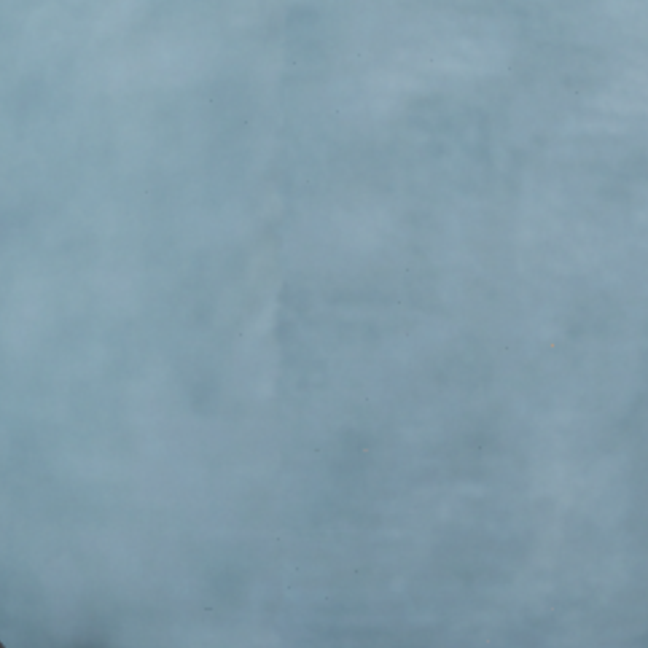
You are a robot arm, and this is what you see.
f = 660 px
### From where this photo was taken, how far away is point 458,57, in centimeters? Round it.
Around 9 centimeters

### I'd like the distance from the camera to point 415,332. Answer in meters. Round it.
Around 0.09 meters

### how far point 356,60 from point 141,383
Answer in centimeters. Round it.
Around 6 centimeters

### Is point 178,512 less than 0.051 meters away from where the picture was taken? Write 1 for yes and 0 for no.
0

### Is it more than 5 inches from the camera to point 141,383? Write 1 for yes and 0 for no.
0

